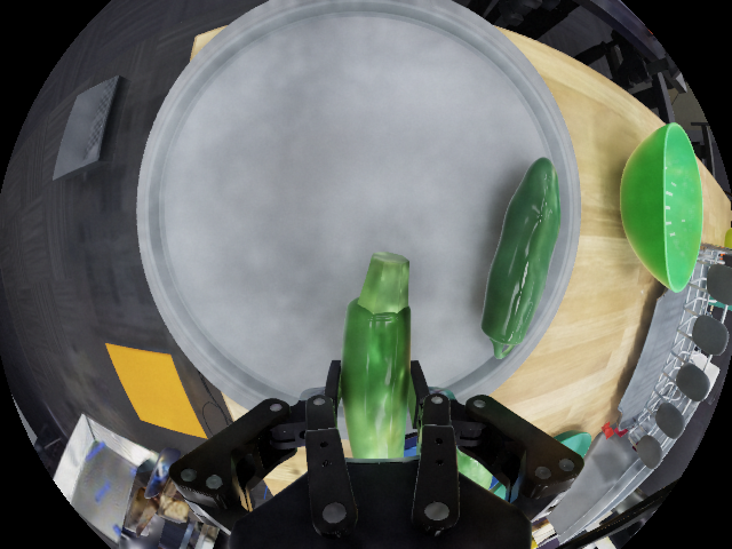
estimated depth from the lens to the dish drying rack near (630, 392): 20 centimeters
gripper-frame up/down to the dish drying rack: 12 centimeters down
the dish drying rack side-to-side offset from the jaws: 38 centimeters to the right
